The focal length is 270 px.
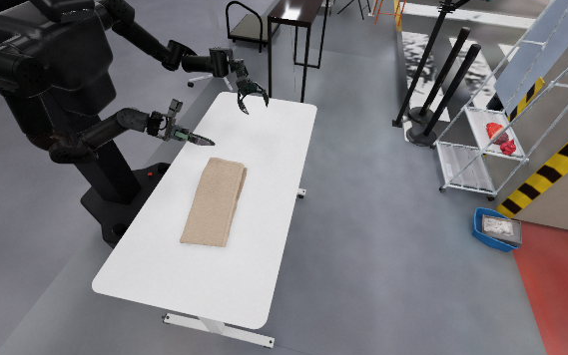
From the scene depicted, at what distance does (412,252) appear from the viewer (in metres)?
1.86

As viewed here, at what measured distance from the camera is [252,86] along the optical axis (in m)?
1.31

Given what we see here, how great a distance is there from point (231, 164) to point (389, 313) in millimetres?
1280

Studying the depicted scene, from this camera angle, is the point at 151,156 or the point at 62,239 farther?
the point at 151,156

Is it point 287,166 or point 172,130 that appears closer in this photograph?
point 172,130

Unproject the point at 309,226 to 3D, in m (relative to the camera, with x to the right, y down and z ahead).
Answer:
(0.187, 0.354, 1.968)

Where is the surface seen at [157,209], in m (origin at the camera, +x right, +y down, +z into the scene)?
(-0.505, 0.128, 1.108)

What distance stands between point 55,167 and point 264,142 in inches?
76.69

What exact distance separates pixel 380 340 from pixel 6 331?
6.623 ft

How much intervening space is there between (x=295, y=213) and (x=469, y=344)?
1.28 meters

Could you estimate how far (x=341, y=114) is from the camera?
9.322ft

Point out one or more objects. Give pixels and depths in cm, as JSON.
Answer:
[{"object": "folded brown towel", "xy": [221, 177], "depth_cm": 117.3}, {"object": "grey tray", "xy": [502, 239], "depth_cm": 183.9}, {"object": "rack", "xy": [475, 124], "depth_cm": 205.0}]

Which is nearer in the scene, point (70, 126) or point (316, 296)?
point (70, 126)

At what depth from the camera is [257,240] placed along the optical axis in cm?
102.6

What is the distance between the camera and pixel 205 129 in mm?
1432

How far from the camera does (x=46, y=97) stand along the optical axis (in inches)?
42.58

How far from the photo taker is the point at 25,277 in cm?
169.2

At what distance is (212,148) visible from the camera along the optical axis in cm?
134.2
